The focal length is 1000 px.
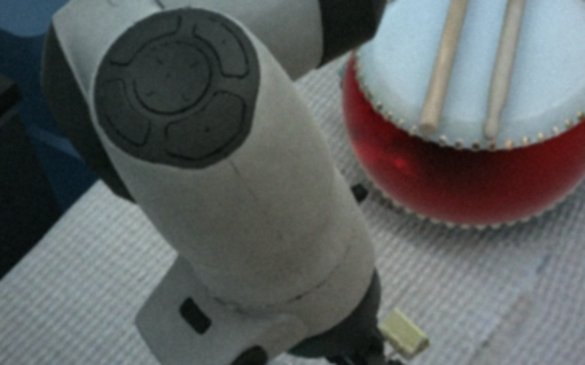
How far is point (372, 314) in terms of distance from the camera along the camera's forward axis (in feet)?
1.821

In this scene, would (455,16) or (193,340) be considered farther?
(455,16)

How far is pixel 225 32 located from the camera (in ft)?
1.316

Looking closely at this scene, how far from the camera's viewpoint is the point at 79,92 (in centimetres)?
46.2

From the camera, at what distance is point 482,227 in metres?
0.858

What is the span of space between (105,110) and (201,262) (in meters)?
0.087

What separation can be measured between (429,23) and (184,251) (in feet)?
1.555

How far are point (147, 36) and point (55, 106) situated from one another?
91mm

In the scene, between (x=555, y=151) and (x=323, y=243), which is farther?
(x=555, y=151)

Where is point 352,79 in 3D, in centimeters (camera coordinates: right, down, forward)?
(5.1, -8.7, 85.0)

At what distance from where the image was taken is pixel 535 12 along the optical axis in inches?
33.50

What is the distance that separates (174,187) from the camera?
395mm

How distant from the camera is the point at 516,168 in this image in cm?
78.6

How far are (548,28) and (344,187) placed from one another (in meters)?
0.415

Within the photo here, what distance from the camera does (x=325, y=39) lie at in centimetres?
48.8

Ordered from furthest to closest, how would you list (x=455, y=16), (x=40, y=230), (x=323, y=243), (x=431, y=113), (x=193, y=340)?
(x=40, y=230)
(x=455, y=16)
(x=431, y=113)
(x=193, y=340)
(x=323, y=243)

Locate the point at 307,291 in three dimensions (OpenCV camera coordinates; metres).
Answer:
(0.007, 0.052, 0.478)

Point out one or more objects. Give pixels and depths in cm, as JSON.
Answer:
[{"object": "yellow binder clip", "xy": [396, 327], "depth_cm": 69.0}]
